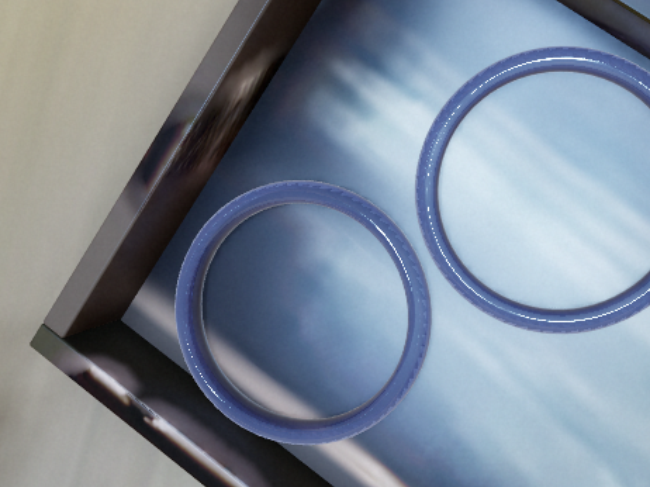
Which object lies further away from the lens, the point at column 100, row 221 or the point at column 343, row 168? the point at column 100, row 221
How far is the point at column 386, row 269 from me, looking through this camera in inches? approximately 6.9 inches
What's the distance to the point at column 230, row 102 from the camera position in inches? approximately 6.6 inches
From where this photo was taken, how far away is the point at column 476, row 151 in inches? approximately 6.5 inches
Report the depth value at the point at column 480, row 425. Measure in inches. approximately 6.7 inches
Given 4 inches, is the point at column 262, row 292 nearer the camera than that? nope
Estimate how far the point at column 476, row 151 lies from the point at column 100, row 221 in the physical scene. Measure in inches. approximately 4.5 inches
